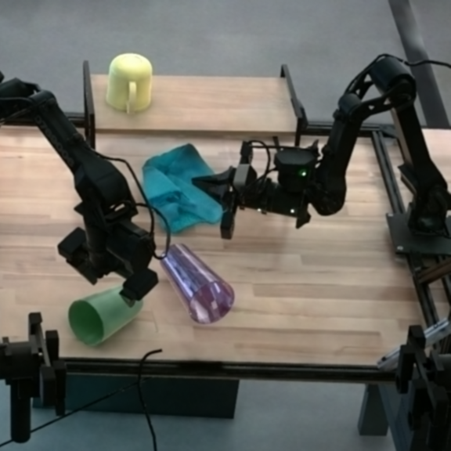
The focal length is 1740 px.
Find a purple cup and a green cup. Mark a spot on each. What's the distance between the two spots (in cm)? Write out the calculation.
Purple cup: at (189, 279), depth ≈ 306.5 cm
Green cup: at (98, 322), depth ≈ 306.3 cm
Offset in the image plane ≈ 17.8 cm
Depth offset = 306.5 - 306.3 = 0.2 cm
Straight-line distance = sqrt(offset in the image plane^2 + depth offset^2) = sqrt(17.8^2 + 0.2^2) = 17.8 cm
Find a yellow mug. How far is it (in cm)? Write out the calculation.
Position in the image: (132, 70)
Opposite edges: (127, 112), (131, 54)
Size in pixels = sqrt((131 - 127)^2 + (112 - 54)^2) = 58 px
Physical size ≈ 11.5 cm
Depth = focal length * physical size / size in pixels = 1740 * 11.5 / 58 = 345.0 cm
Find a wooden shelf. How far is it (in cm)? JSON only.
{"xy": [210, 106], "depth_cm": 339.0}
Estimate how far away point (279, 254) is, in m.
3.260
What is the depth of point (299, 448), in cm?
400.8
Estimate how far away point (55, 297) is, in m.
3.122
